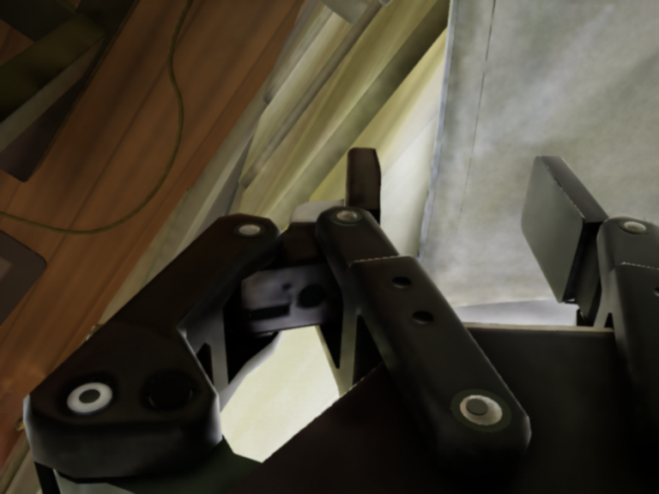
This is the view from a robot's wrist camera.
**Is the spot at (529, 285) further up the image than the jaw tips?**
No.

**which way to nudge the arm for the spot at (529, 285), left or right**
right

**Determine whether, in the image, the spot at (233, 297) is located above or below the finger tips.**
Below.

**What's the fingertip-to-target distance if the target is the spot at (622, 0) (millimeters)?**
70

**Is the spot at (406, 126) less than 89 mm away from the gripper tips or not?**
Yes.

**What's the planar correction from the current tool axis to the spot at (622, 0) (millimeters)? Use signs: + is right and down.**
[48, -41]

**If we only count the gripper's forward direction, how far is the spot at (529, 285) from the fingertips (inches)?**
1.7

